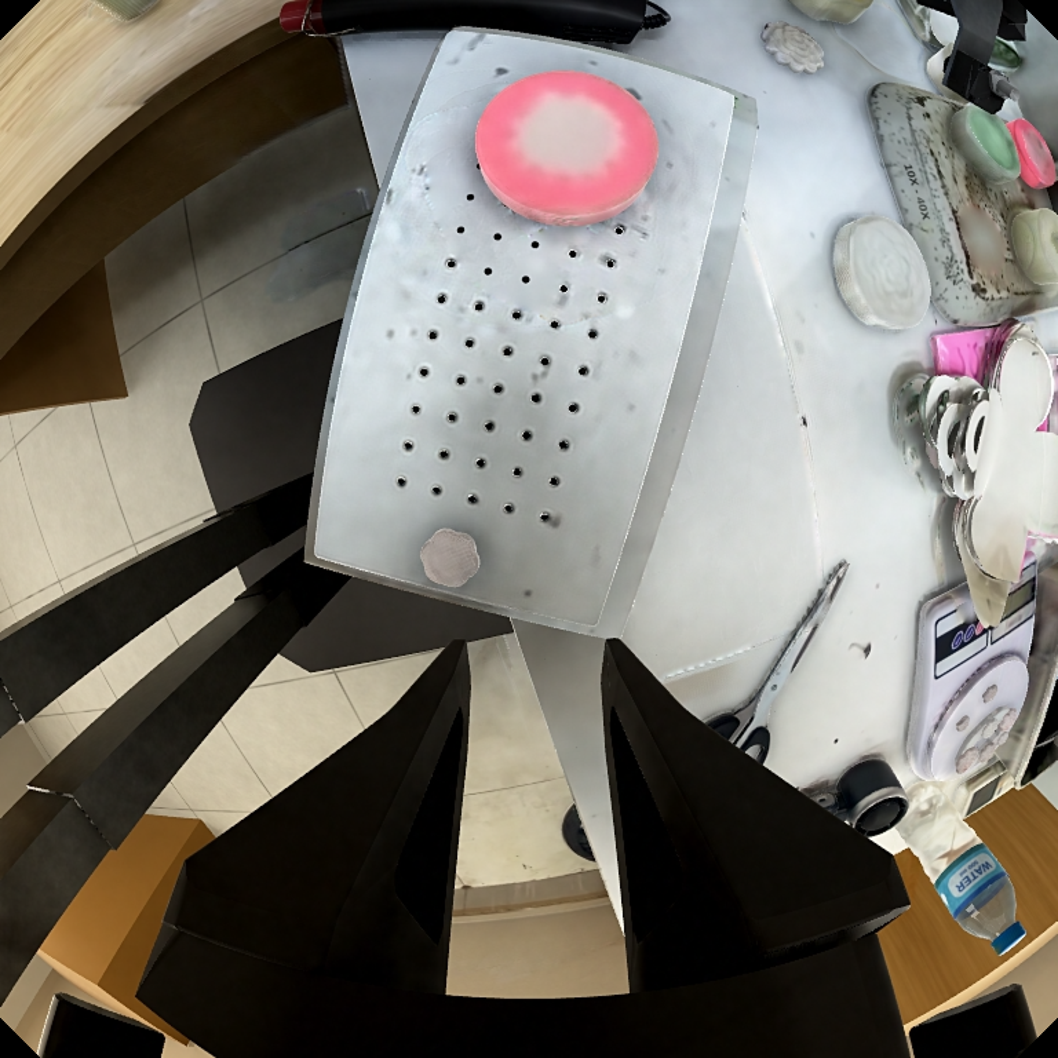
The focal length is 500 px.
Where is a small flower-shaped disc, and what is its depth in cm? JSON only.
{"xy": [448, 547], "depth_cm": 12.9}
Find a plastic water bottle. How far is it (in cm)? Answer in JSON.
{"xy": [933, 818], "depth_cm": 30.2}
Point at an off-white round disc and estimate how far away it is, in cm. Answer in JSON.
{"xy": [872, 270], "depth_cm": 21.6}
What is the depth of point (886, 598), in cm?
29.6
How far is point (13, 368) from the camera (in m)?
0.61
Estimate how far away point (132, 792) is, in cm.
21.1
